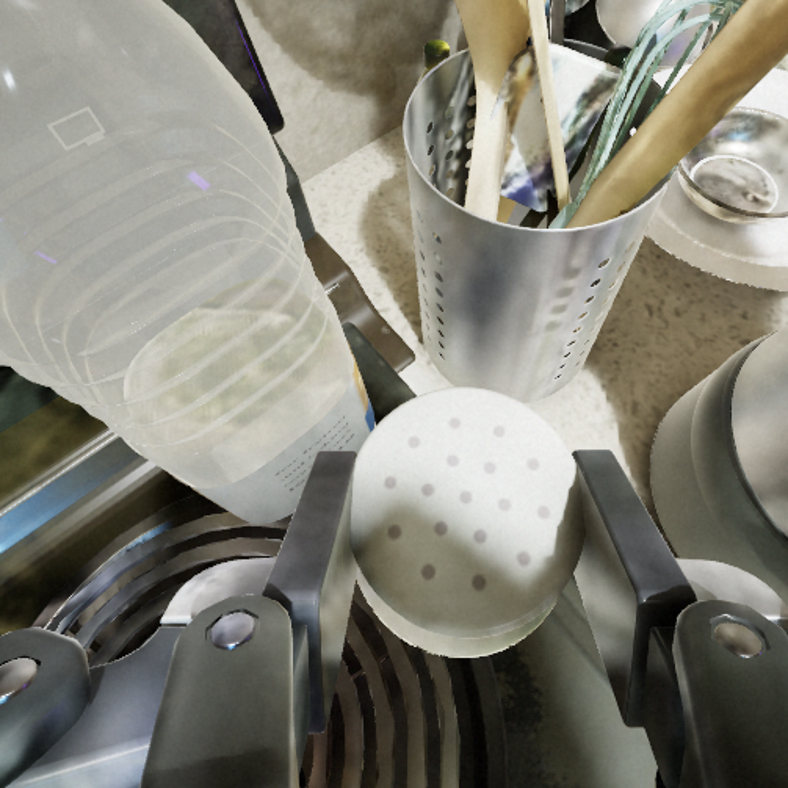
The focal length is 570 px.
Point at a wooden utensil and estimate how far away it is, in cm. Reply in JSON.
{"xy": [534, 13], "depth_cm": 21.4}
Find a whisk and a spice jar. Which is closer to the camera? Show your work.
Whisk: at (628, 66), depth ≈ 22.9 cm
Spice jar: at (487, 497), depth ≈ 9.5 cm
Comparison: 9.5 < 22.9
Closer to the camera: spice jar
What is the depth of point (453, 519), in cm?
9.3
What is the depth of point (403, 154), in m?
0.490
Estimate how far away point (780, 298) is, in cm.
40.8
